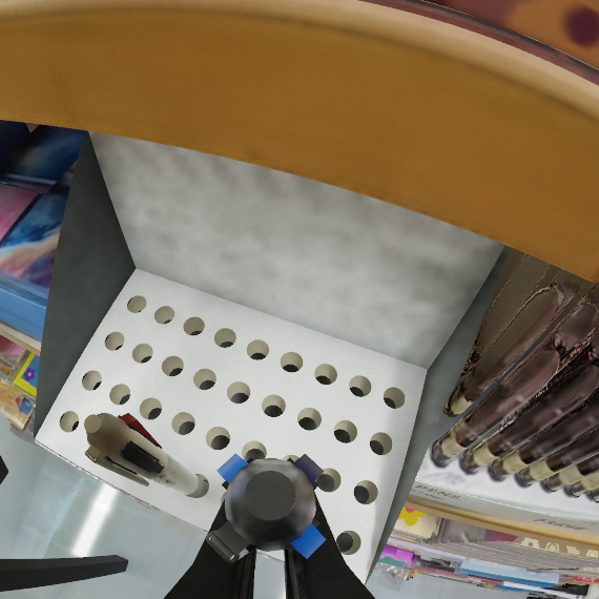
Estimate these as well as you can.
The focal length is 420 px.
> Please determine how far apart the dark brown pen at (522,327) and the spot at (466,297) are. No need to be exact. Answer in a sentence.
Taking depth into account, the dark brown pen at (522,327) and the spot at (466,297) are 4 centimetres apart.
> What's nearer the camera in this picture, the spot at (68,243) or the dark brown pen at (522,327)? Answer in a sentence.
The nearer to the camera, of the spot at (68,243) and the dark brown pen at (522,327), is the dark brown pen at (522,327).
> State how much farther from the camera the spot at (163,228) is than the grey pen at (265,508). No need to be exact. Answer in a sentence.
How much farther the spot at (163,228) is than the grey pen at (265,508) from the camera: 17 centimetres.
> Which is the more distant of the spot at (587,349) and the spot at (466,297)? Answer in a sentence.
Depth comparison of the spot at (587,349) and the spot at (466,297): the farther is the spot at (466,297).
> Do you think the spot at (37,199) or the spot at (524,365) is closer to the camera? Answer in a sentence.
Comparing how far the spot at (37,199) and the spot at (524,365) are from the camera, the nearer is the spot at (524,365).
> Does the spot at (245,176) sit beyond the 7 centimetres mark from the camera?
Yes
